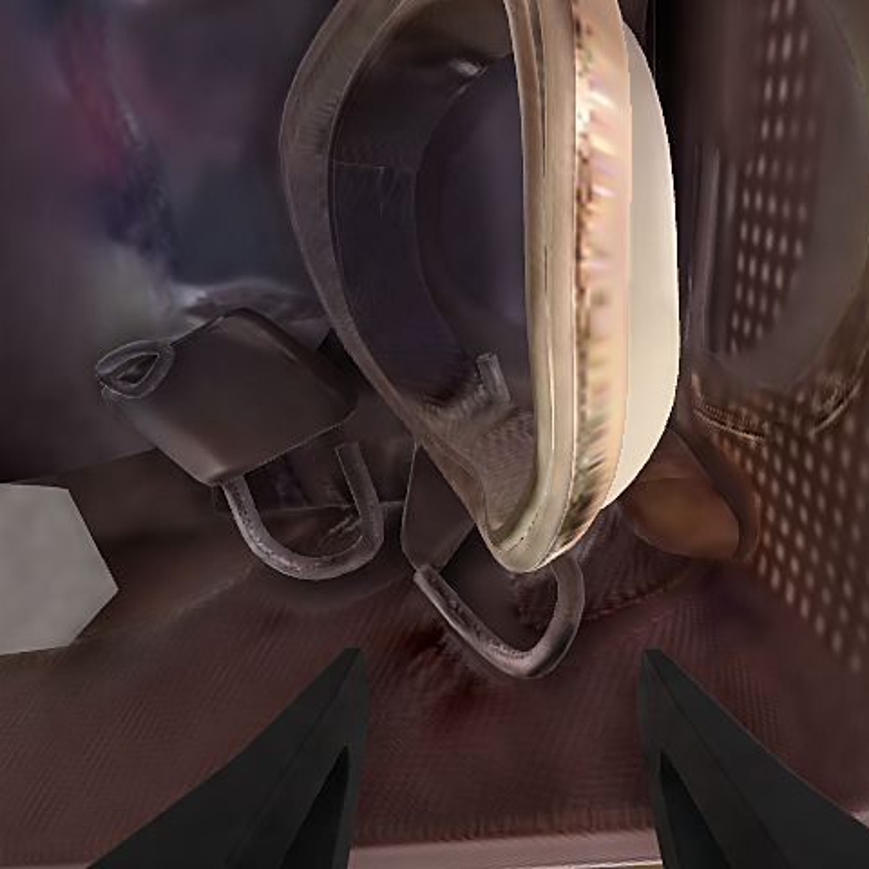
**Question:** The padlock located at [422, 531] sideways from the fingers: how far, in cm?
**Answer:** left by 1.9

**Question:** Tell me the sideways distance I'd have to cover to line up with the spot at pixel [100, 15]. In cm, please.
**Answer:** left by 7.4

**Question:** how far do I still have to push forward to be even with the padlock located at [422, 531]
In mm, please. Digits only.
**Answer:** 54

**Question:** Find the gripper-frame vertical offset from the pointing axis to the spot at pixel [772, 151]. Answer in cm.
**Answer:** up by 8.0

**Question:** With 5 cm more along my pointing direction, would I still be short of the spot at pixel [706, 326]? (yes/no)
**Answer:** yes

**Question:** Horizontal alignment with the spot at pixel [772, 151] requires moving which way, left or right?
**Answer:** right

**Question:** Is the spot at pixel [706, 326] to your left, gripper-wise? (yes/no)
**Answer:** no

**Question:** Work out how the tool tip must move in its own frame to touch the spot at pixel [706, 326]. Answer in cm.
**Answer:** right by 4.5; up by 4.4; forward by 6.1

